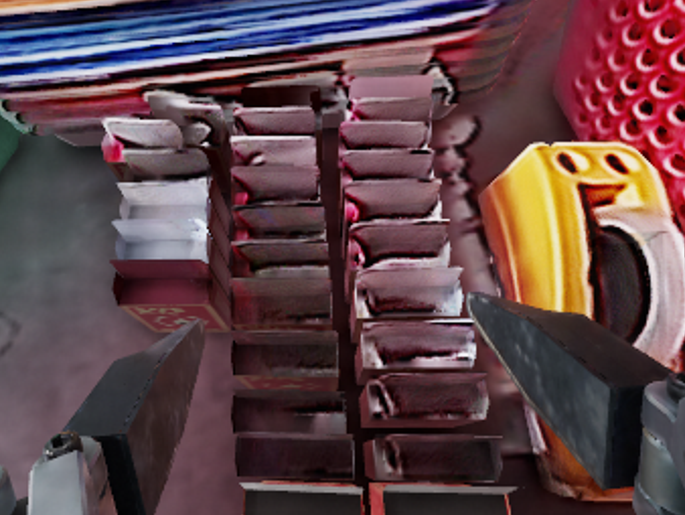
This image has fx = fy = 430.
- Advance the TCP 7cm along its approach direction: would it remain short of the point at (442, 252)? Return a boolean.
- True
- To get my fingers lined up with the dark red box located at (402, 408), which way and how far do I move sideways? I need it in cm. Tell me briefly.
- Something like 4.8cm to the right.
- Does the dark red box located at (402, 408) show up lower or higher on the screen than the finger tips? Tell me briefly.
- In the image, the dark red box located at (402, 408) appears lower than the finger tips.
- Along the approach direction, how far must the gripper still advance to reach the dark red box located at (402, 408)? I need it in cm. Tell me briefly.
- 7.8cm in the pointing direction.
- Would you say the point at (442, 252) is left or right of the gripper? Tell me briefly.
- right
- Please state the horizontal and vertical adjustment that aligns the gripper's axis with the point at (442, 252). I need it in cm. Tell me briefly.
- Move the gripper 8.4cm to the right and 2.3cm down.
